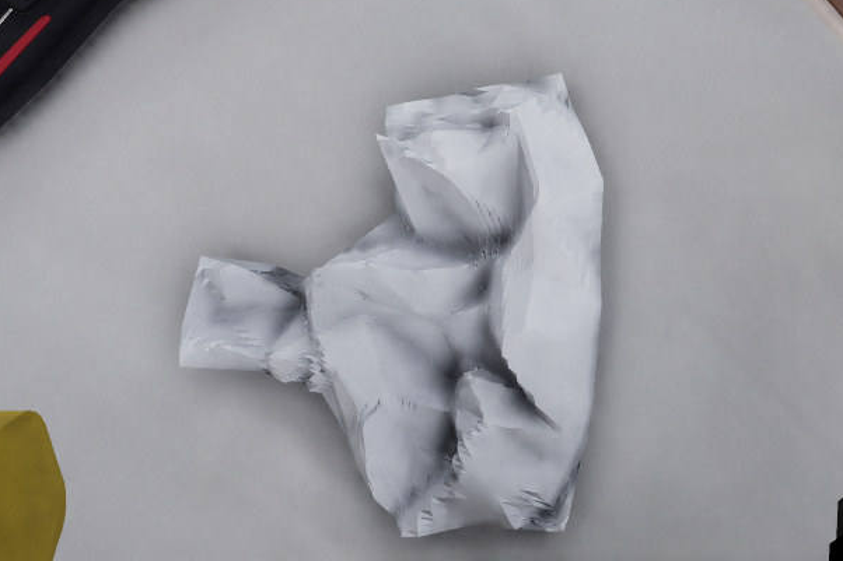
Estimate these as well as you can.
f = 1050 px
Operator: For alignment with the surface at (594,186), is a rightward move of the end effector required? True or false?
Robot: True
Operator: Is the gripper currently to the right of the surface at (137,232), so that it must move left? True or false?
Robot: True
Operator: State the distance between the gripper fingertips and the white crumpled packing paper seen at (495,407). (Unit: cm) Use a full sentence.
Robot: The Euclidean distance from the gripper fingertips to the white crumpled packing paper seen at (495,407) is 15.3 centimeters.
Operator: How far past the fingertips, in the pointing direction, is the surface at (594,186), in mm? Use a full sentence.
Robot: The remaining forward travel before the fingers are even with the surface at (594,186) is 143 millimeters.
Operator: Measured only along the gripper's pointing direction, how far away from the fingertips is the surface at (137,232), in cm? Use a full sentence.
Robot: The along-axis distance from the fingertips to the surface at (137,232) works out to 15.8 centimeters.
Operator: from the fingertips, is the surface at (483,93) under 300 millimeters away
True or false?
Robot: True
